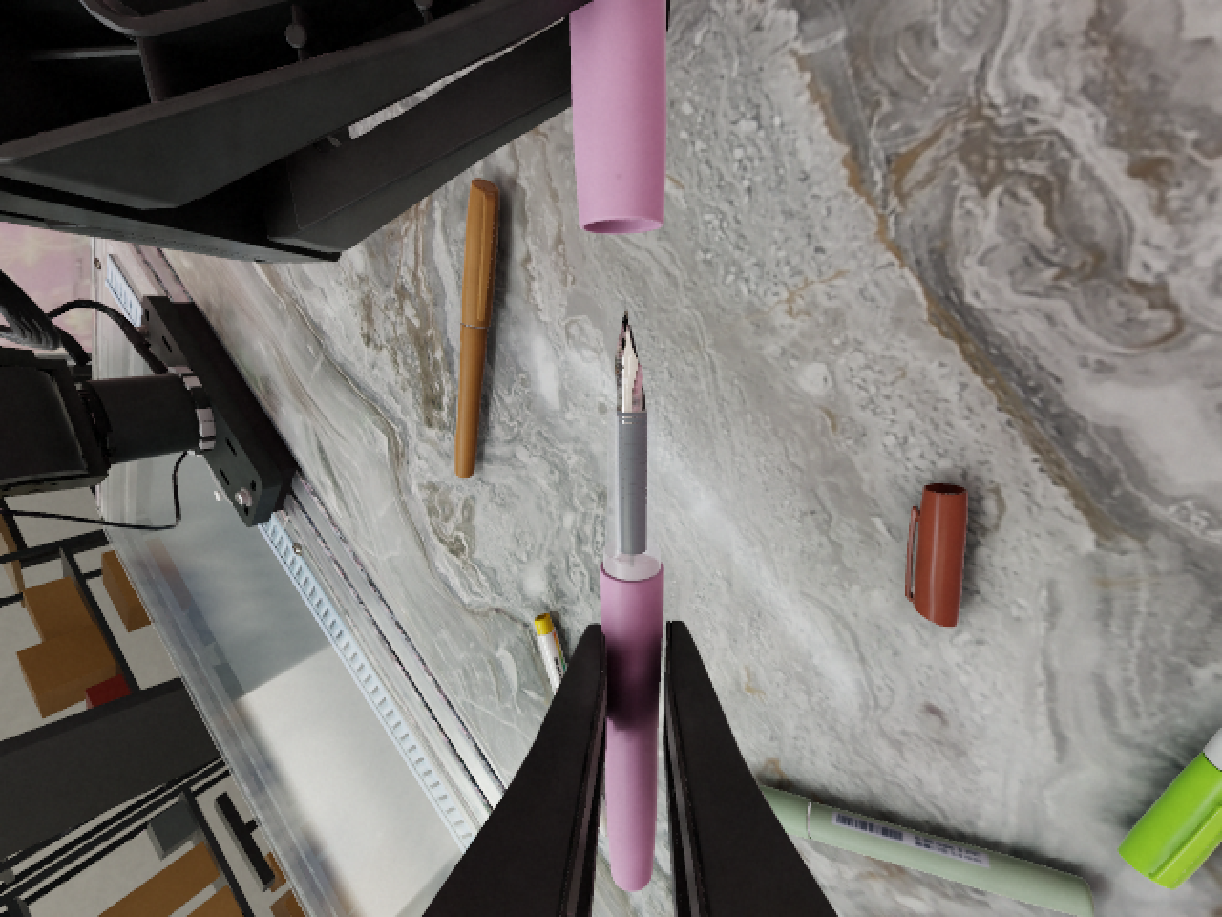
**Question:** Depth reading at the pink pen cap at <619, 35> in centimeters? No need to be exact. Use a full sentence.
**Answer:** The distance from the camera to the pink pen cap at <619, 35> is 6 centimeters.

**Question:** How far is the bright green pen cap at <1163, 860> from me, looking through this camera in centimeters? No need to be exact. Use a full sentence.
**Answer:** The camera is separated from the bright green pen cap at <1163, 860> by 13 centimeters.

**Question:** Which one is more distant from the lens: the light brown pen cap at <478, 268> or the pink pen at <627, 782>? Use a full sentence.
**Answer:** When the light brown pen cap at <478, 268> and the pink pen at <627, 782> are compared by camera distance, the farther is the light brown pen cap.

